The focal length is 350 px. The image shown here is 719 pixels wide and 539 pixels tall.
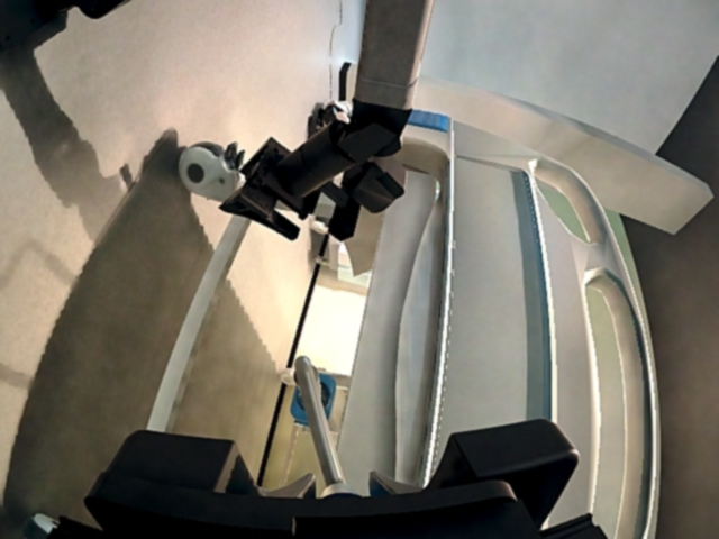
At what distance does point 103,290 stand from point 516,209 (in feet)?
2.214

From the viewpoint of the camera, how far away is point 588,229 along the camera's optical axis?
459 mm

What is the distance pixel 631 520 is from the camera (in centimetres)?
22.8

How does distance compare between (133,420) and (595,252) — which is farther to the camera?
(133,420)

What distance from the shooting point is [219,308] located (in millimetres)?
1025

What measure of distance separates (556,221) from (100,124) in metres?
0.695

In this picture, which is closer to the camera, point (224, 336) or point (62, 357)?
point (62, 357)

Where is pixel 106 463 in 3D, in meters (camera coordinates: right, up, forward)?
(-0.519, -0.397, 0.493)

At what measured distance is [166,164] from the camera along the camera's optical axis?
0.609 meters

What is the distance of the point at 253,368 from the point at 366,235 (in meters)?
1.096

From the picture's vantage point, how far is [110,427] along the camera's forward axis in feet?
1.702

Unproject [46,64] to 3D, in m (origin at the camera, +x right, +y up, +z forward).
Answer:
(-0.401, 0.263, 0.254)

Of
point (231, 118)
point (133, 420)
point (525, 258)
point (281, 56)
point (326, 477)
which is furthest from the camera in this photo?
point (281, 56)

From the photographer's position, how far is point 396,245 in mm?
448

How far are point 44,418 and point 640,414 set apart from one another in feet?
2.741

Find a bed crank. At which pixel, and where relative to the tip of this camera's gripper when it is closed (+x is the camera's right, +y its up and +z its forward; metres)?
[310, 374], offset (-0.021, 0.031, 0.068)

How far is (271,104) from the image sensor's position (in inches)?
42.33

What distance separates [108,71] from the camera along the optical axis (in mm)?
370
